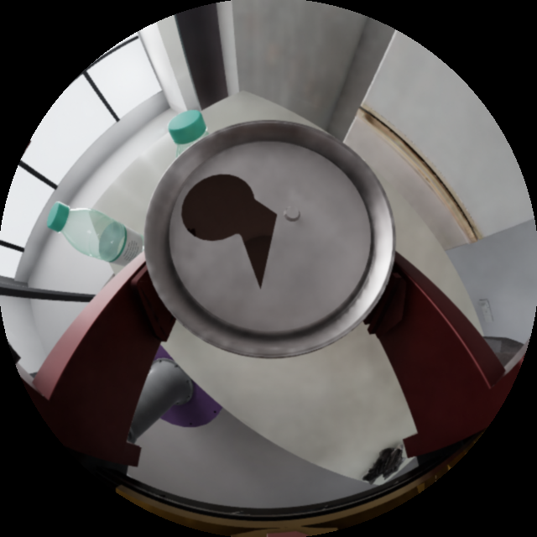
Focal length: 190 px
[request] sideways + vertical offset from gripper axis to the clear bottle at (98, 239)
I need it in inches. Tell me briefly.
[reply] Shift 8.4 inches left and 0.9 inches down.
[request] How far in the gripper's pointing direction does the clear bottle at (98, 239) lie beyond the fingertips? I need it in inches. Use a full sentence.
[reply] Measured along the approach axis, the fingertips are short of the clear bottle at (98, 239) by 3.7 inches.
